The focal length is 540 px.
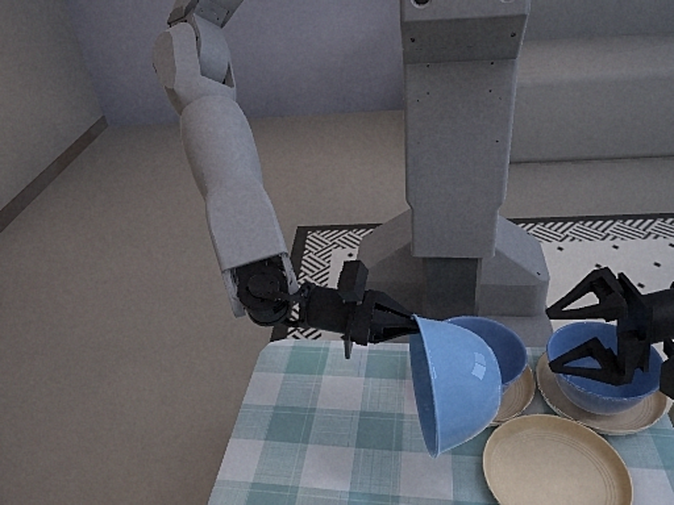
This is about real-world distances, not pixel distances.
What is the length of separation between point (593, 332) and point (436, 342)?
17.93 inches

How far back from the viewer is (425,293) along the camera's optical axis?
1174mm

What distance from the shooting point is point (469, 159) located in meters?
0.966

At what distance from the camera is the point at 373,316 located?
26.26 inches

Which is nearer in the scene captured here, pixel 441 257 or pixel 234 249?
pixel 234 249

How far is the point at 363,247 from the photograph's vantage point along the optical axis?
4.831ft

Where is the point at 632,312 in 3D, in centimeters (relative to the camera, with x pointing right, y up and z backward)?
(33.8, -6.8, -61.8)

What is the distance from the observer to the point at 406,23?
2.622 feet

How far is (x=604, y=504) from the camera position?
29.29 inches

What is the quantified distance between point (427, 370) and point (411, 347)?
0.121ft

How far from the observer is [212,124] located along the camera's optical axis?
77.7 centimetres

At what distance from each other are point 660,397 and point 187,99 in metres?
0.880

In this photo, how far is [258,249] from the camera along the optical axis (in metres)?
0.715

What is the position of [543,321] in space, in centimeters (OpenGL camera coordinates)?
(50.9, -17.1, -133.5)

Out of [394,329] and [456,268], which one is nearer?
[394,329]

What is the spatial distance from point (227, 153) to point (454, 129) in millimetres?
408

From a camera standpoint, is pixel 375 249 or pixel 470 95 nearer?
pixel 470 95
